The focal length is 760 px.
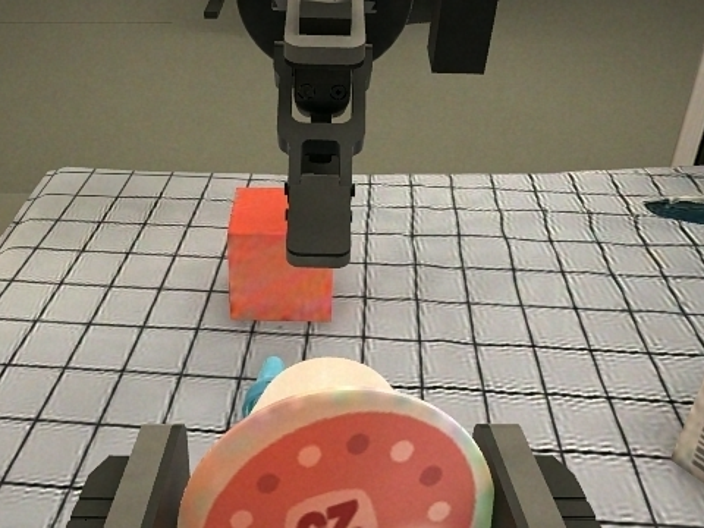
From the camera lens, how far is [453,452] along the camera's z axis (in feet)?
0.371

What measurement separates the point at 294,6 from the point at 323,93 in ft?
0.222

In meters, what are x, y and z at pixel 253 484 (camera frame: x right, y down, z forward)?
(-0.015, 0.033, 0.114)

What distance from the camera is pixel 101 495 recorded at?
0.113 metres

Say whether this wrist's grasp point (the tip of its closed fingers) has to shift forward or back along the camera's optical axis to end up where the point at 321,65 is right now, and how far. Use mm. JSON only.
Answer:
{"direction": "forward", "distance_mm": 77}

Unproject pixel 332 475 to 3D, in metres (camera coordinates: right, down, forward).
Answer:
(-0.003, 0.032, 0.113)

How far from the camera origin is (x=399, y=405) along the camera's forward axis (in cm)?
10.9

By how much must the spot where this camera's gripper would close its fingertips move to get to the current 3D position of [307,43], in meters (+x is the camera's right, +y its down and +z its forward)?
(-0.008, -0.096, 0.074)

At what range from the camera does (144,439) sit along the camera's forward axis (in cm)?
11.9

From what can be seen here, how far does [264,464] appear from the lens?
0.112 metres

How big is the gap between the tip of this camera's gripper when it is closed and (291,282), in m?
0.388

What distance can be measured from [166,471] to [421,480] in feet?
0.125

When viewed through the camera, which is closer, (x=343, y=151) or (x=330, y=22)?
(x=330, y=22)

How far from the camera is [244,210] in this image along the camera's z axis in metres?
0.521

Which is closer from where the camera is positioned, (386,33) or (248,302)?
(386,33)

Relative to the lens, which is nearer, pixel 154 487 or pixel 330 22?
pixel 154 487

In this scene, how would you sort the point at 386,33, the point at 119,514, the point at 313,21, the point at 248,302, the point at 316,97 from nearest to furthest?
1. the point at 119,514
2. the point at 313,21
3. the point at 316,97
4. the point at 386,33
5. the point at 248,302

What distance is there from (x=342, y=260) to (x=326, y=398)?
0.484 feet

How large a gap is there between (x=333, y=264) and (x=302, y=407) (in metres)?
0.148

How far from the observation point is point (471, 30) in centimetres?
35.2

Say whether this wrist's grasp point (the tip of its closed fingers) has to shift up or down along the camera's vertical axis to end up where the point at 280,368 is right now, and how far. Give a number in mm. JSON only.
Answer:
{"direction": "down", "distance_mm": 26}

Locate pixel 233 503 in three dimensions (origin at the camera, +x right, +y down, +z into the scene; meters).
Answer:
(-0.018, 0.036, 0.115)

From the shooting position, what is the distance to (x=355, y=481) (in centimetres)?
11.4

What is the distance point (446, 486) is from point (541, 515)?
15mm

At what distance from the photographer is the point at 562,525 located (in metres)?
0.104

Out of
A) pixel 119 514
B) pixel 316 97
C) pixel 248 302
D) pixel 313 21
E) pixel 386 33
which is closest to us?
pixel 119 514

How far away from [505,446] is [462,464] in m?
0.010
